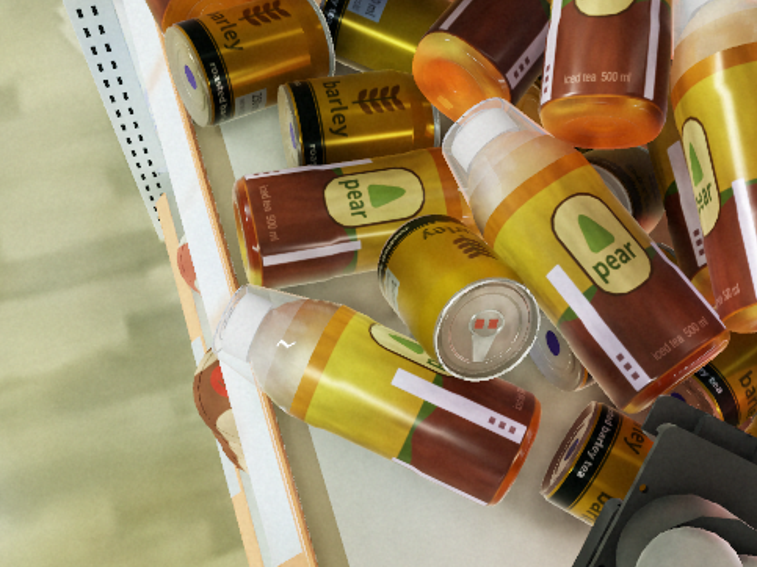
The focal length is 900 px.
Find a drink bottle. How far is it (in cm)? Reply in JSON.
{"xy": [334, 356], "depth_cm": 48.9}
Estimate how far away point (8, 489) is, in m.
1.452
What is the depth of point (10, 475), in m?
1.459
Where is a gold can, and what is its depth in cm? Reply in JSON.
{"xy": [223, 55], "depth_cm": 55.4}
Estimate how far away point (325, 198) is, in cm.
52.6
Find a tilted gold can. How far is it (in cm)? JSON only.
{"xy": [447, 314], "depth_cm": 46.7}
